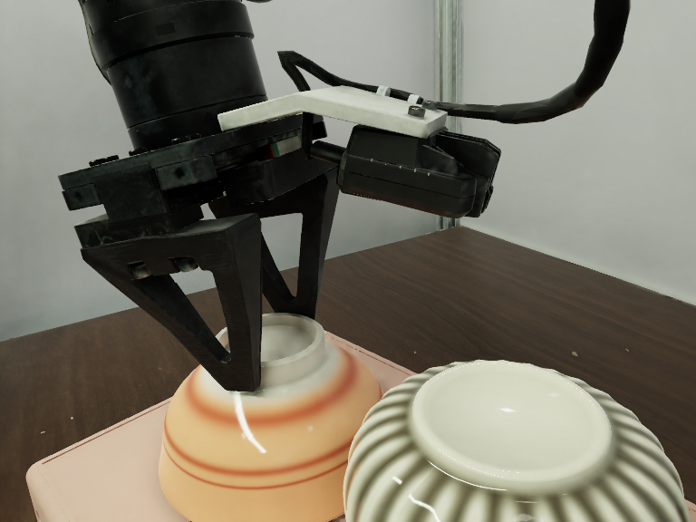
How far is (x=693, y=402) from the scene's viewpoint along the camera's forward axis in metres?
0.401

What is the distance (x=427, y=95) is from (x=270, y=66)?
0.887 ft

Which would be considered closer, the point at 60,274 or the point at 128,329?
the point at 128,329

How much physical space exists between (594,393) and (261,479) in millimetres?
126

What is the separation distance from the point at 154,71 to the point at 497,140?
0.689 m

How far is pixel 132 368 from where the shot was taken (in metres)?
0.500

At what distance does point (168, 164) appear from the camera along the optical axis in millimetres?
166

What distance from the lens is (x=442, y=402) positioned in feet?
0.542

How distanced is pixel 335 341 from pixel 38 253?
465 mm

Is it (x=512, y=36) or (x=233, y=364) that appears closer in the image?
(x=233, y=364)

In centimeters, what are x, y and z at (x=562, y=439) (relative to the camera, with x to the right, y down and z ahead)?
(6.0, 5.0, 14.7)

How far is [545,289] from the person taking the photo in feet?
1.987

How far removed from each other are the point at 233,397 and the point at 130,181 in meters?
0.098

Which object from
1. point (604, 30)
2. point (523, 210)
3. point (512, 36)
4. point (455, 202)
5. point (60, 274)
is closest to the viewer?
point (604, 30)

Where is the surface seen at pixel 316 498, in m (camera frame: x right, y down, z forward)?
(-0.012, 0.095, 0.210)

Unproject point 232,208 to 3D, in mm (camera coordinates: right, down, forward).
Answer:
(-57, -26, 261)

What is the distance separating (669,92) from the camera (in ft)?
1.848

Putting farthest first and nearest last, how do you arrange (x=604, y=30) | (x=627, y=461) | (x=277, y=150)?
1. (x=277, y=150)
2. (x=627, y=461)
3. (x=604, y=30)

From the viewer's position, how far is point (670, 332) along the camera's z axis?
50.1 cm

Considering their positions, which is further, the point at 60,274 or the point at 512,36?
the point at 512,36

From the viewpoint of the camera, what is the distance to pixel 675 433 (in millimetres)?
371

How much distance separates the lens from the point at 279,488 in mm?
206

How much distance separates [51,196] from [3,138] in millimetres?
78
